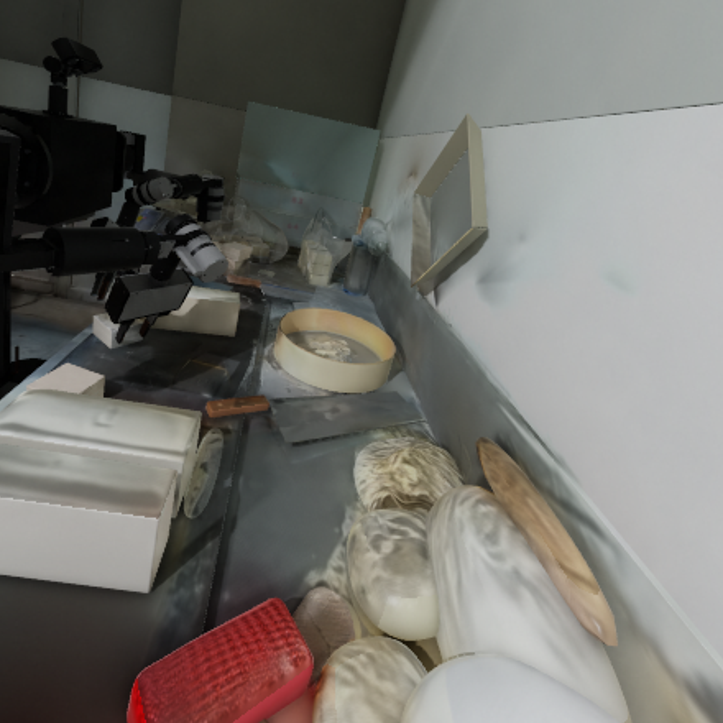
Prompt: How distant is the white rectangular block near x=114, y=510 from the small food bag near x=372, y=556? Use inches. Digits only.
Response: 12.0

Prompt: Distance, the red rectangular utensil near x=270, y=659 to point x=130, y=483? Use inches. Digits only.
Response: 8.2

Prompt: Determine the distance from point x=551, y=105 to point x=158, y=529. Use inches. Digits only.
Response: 31.2

